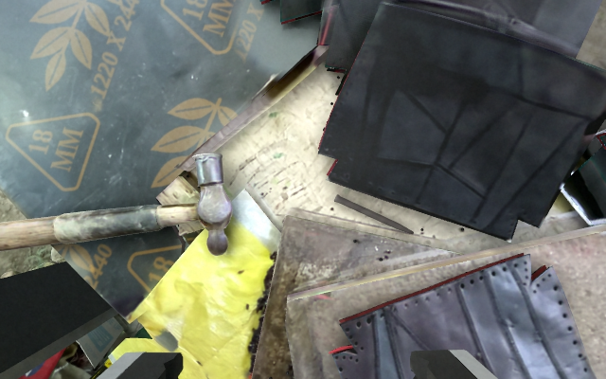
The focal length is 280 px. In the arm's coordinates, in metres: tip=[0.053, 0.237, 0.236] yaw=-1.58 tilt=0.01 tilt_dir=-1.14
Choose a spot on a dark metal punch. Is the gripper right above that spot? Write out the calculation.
Dark metal punch: pixel (404, 229)
Where the gripper would land: (295, 250)
Gap right in the picture: about 0.114 m
Gap up in the picture: about 0.020 m
Picture right, in the arm's axes = (cos(yaw), sin(yaw)) = (cos(-1.58), sin(-1.58)) = (-0.009, -1.000)
Picture up, in the arm's axes = (-sin(yaw), cos(yaw)) = (1.000, -0.009)
Move = gap right * picture right + gap up * picture up = 0.114 * (-0.009, -1.000) + 0.020 * (1.000, -0.009) = (0.019, -0.114) m
Target = tip + move = (0.053, 0.237) + (0.019, -0.114) = (0.072, 0.123) m
Distance to move = sqrt(0.019^2 + (-0.114)^2) = 0.116 m
Lined up (within 0.02 m)? 0.116 >= 0.02, so no
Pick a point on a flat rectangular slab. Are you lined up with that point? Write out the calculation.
Flat rectangular slab: pixel (320, 244)
Where the gripper would land: (295, 250)
Gap right in the picture: about 0.025 m
Gap up in the picture: about 0.006 m
Picture right, in the arm's axes = (cos(yaw), sin(yaw)) = (cos(-1.58), sin(-1.58)) = (-0.009, -1.000)
Picture up, in the arm's axes = (-sin(yaw), cos(yaw)) = (1.000, -0.009)
Move = gap right * picture right + gap up * picture up = 0.025 * (-0.009, -1.000) + 0.006 * (1.000, -0.009) = (0.006, -0.025) m
Target = tip + move = (0.053, 0.237) + (0.006, -0.025) = (0.059, 0.212) m
Distance to move = sqrt(0.006^2 + (-0.025)^2) = 0.026 m
Lined up (within 0.02 m)? 0.026 >= 0.02, so no
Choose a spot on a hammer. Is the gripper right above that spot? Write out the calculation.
Hammer: pixel (66, 225)
Where the gripper would land: (295, 250)
Gap right in the picture: about -0.208 m
Gap up in the picture: about 0.025 m
Picture right, in the arm's axes = (cos(yaw), sin(yaw)) = (cos(-1.58), sin(-1.58)) = (-0.009, -1.000)
Picture up, in the arm's axes = (-sin(yaw), cos(yaw)) = (1.000, -0.009)
Move = gap right * picture right + gap up * picture up = -0.208 * (-0.009, -1.000) + 0.025 * (1.000, -0.009) = (0.027, 0.208) m
Target = tip + move = (0.053, 0.237) + (0.027, 0.208) = (0.080, 0.445) m
Distance to move = sqrt(0.027^2 + 0.208^2) = 0.210 m
Lined up (within 0.02 m)? 0.210 >= 0.02, so no
